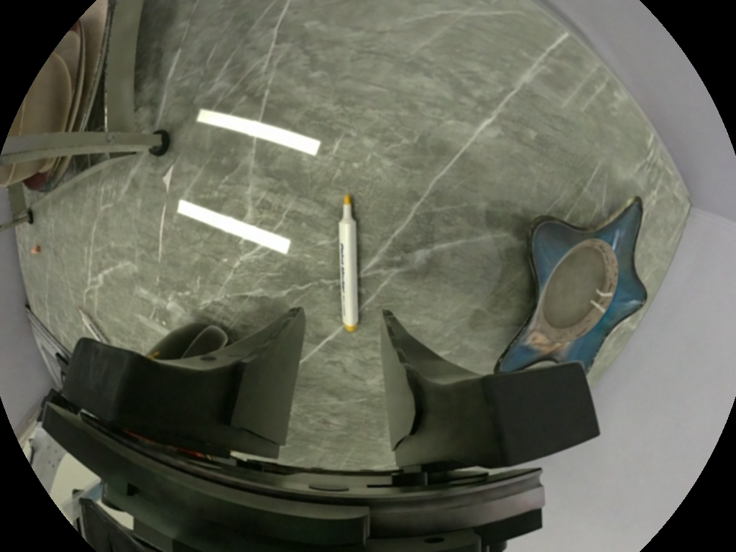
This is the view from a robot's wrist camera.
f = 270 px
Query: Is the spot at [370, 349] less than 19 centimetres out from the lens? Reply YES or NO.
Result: NO.
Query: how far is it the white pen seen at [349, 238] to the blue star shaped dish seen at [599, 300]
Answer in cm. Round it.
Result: 27 centimetres.
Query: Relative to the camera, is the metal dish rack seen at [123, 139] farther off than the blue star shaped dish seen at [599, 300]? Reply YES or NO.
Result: NO.
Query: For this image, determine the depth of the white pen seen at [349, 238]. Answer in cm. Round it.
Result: 19 centimetres.
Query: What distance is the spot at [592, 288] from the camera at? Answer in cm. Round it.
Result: 21 centimetres.
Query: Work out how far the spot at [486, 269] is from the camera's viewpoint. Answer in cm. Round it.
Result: 21 centimetres.
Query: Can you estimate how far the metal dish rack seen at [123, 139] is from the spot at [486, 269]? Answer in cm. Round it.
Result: 31 centimetres.
